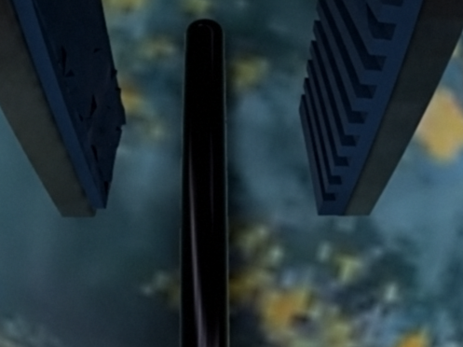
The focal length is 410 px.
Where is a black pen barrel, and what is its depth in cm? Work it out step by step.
Pixel: (197, 145)
Endpoints: (180, 191), (227, 191)
Span in pixels = 227 − 180 = 47 px
True span ≈ 1.0 cm
Distance = focal length × true span ÷ span in pixels = 410 × 1.0 ÷ 47 = 8.7 cm
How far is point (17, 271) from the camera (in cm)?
9.9
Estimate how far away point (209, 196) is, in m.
0.088
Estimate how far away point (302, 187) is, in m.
0.099
